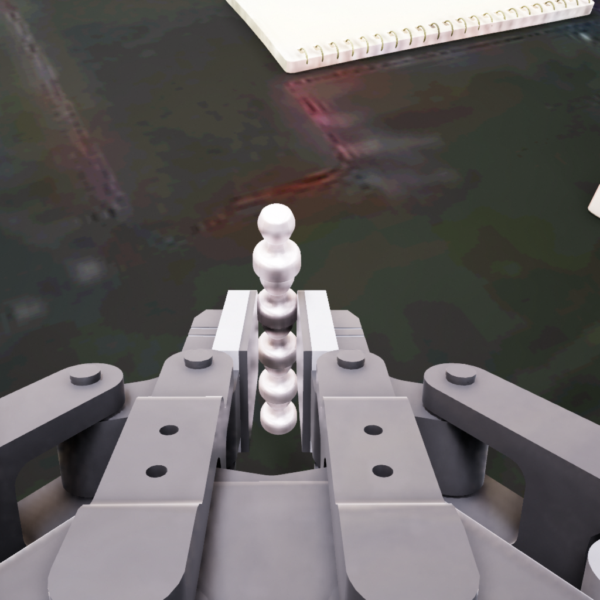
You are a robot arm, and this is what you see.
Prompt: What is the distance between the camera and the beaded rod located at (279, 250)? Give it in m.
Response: Approximately 0.142 m.

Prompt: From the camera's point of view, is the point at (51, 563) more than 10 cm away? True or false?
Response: False.

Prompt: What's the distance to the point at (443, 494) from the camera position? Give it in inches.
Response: Approximately 4.4 in.

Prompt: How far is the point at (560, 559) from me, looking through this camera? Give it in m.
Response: Approximately 0.093 m.

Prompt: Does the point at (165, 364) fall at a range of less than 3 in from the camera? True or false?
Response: False.

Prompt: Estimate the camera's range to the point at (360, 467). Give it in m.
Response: Approximately 0.078 m.

